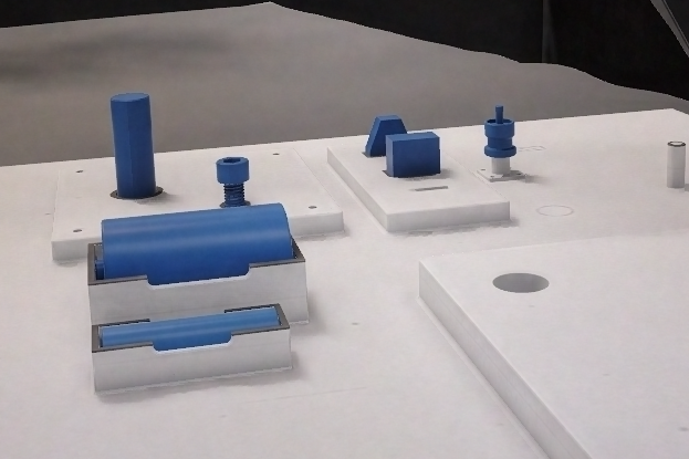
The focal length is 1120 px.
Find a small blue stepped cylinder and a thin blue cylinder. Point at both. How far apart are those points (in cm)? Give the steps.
Small blue stepped cylinder: at (497, 132), depth ≈ 49.7 cm
Thin blue cylinder: at (205, 335), depth ≈ 31.3 cm
Difference in the image plane ≈ 11.8 cm
Depth difference = 49.7 - 31.3 = 18.4 cm
Total distance = sqrt(difference in the image plane^2 + depth difference^2) = sqrt(11.8^2 + 18.4^2) = 21.9 cm
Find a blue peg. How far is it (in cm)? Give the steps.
Pixel: (124, 111)
Edges: (129, 92), (137, 197)
Apparent size = sqrt((137 - 129)^2 + (197 - 92)^2) = 105 px
Physical size ≈ 4.3 cm
Depth = focal length * physical size / apparent size = 1120 * 4.3 / 105 = 45.9 cm
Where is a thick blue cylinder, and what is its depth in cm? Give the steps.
Pixel: (251, 241)
Edges: (102, 254), (290, 237)
Apparent size = sqrt((290 - 102)^2 + (254 - 237)^2) = 189 px
Physical size ≈ 5.7 cm
Depth = focal length * physical size / apparent size = 1120 * 5.7 / 189 = 33.8 cm
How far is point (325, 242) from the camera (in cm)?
42.5
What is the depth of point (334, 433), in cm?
28.0
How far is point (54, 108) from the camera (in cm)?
73.1
